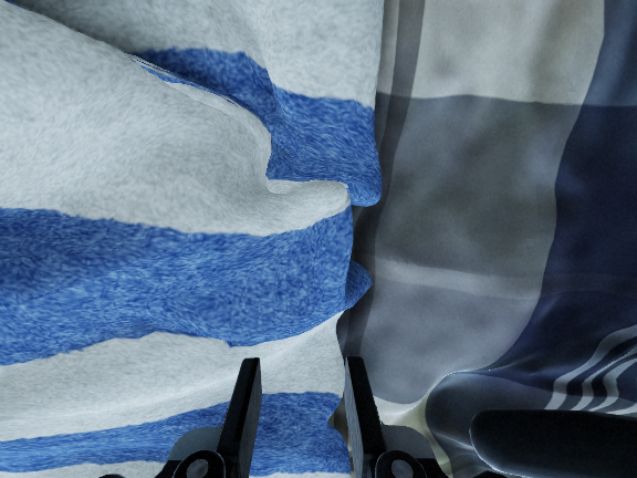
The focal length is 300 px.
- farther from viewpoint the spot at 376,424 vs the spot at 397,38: spot at 397,38
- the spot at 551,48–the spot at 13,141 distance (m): 0.19
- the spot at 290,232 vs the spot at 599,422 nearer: spot at 290,232
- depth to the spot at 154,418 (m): 0.13
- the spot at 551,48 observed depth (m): 0.12
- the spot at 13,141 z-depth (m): 0.09
